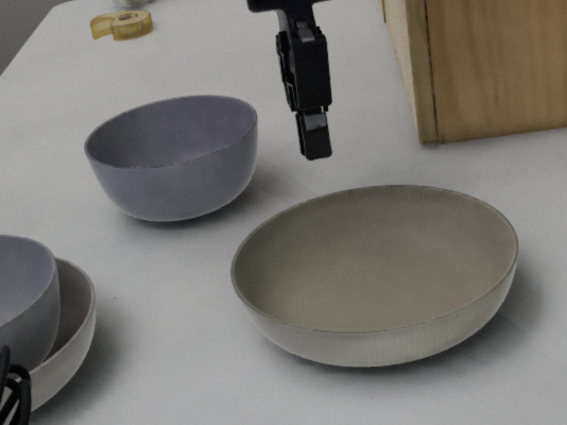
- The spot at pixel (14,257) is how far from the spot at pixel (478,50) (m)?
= 0.481
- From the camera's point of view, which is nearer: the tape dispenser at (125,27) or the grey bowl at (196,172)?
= grey bowl
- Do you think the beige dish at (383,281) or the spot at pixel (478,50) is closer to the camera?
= beige dish at (383,281)
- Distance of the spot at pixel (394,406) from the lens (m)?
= 0.724
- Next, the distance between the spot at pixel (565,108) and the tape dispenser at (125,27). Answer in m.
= 0.723
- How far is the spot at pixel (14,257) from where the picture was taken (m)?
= 0.865
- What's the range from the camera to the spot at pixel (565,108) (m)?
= 1.060
